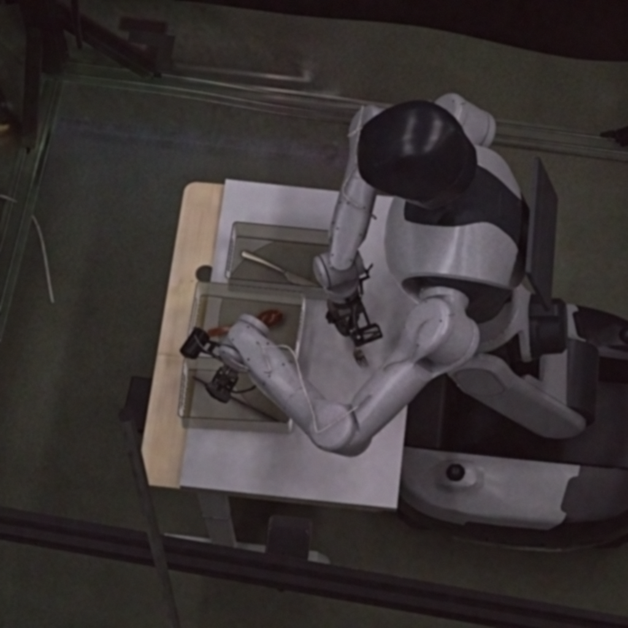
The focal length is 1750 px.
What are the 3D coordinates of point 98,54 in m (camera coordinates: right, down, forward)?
(-0.641, -0.773, 5.204)

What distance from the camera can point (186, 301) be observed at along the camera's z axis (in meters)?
4.217

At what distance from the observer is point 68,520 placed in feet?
8.376

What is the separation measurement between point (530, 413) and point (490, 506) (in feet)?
0.997

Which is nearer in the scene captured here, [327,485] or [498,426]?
[327,485]

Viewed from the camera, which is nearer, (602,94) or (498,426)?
(498,426)

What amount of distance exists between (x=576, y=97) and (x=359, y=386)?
147.1 centimetres

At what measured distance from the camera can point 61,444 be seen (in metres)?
4.732

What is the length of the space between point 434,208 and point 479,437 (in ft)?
3.778

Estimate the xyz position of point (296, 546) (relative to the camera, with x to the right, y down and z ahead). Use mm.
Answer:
(-27, 354, 2660)

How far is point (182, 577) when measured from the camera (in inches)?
180.57

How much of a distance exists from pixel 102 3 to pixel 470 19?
1108 mm

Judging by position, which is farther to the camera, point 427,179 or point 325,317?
point 325,317

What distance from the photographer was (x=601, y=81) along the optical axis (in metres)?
5.152

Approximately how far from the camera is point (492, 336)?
380.8cm

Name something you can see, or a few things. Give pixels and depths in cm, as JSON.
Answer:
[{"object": "table knife", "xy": [296, 279], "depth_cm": 420.2}]

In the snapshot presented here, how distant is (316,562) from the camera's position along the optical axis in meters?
2.534

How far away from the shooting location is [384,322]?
13.646ft
